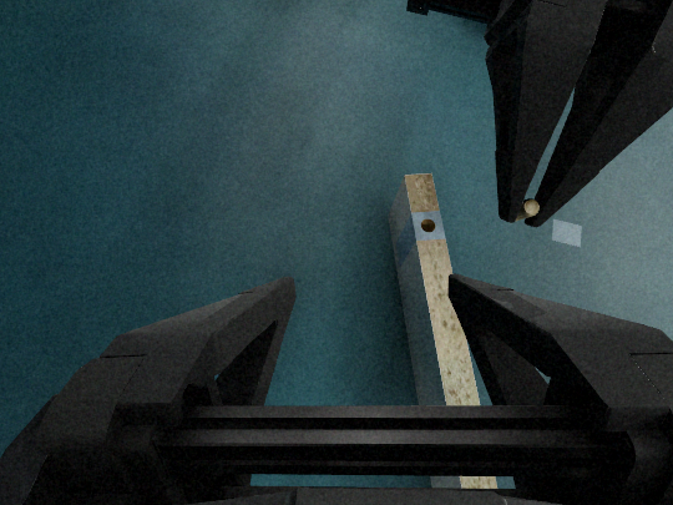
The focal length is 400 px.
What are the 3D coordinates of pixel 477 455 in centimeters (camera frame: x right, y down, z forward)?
(2.8, 4.0, 7.8)

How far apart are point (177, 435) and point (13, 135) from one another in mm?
305

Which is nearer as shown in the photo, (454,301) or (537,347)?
(537,347)

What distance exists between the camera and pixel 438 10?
18.0 cm

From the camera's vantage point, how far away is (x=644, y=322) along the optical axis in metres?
0.262

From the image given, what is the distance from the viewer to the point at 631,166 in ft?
0.998

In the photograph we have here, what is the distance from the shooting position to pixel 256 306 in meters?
0.125

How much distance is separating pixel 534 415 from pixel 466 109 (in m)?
0.283

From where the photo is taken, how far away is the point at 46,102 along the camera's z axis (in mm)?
296

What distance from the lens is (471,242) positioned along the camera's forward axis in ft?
0.903

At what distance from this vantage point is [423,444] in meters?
0.077

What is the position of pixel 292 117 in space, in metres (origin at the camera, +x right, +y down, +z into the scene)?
(-0.033, -0.101, 0.303)

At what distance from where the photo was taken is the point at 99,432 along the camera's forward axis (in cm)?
7.7

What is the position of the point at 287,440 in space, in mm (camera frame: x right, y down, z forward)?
(-10, 38, 80)

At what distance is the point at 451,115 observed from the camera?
1.023ft

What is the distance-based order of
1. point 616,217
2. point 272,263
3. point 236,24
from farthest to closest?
1. point 236,24
2. point 616,217
3. point 272,263

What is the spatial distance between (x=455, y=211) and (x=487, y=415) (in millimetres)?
217

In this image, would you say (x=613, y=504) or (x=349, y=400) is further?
(x=349, y=400)

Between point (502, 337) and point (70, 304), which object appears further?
point (70, 304)

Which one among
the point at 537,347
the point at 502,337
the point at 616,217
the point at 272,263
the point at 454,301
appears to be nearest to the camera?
the point at 537,347

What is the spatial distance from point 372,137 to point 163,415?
0.258 m

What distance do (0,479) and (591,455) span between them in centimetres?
11.3

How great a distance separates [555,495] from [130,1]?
420 mm
